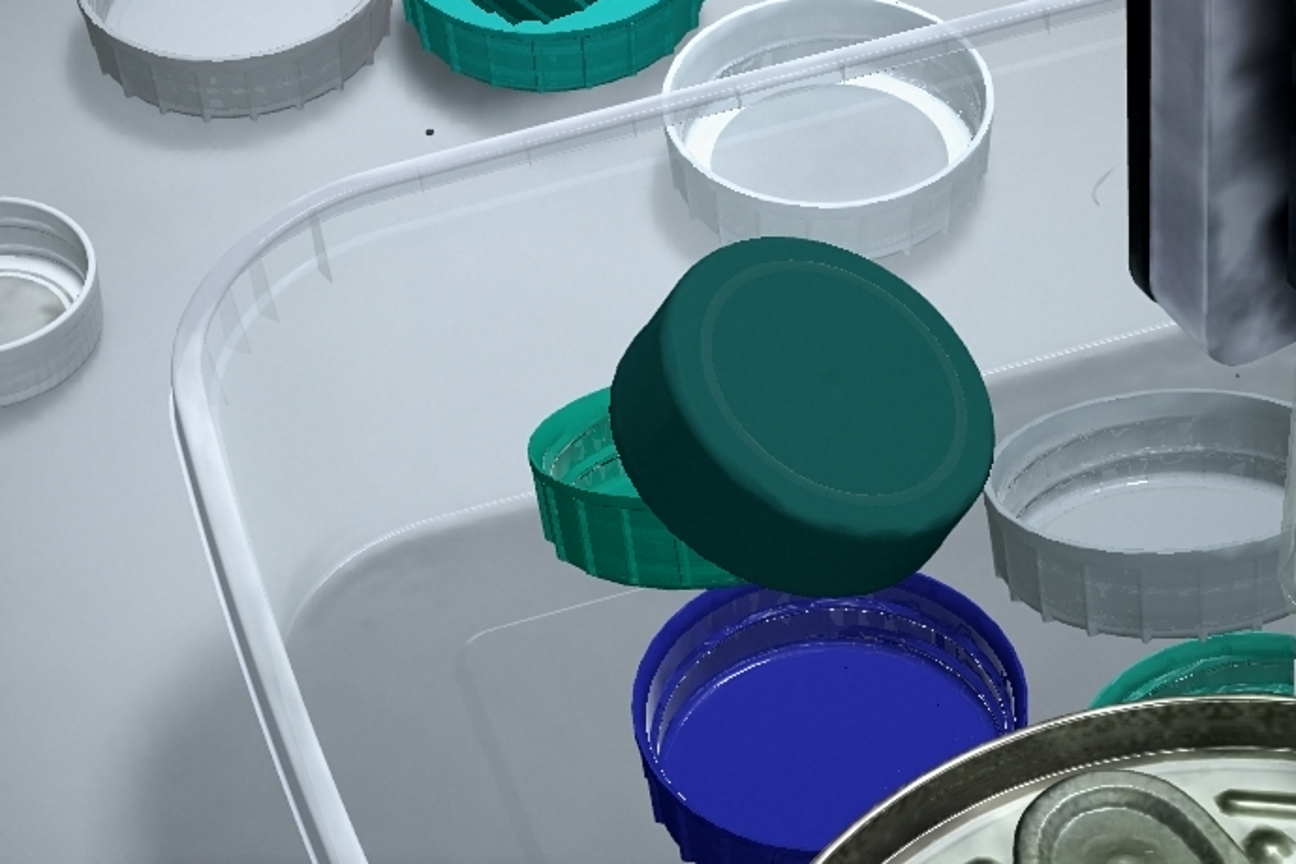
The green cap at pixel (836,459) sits 16.7 inches from the camera.
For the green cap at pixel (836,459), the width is 1.5 inches.
